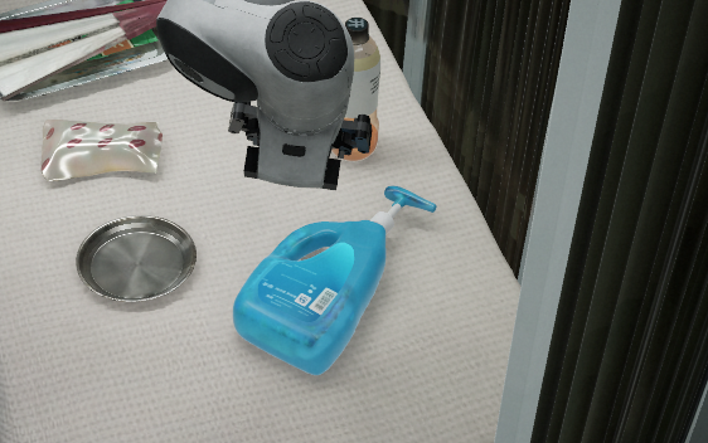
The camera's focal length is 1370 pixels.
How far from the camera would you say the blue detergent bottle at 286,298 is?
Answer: Approximately 1.55 meters.
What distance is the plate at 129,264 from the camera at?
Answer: Approximately 1.66 meters.
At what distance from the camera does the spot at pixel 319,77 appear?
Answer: Approximately 1.15 meters.
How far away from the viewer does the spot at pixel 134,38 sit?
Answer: Approximately 1.93 meters.
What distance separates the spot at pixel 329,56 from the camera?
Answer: Approximately 1.15 meters.
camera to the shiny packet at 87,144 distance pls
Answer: Approximately 1.75 meters.
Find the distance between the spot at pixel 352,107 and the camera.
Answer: Approximately 1.73 meters.
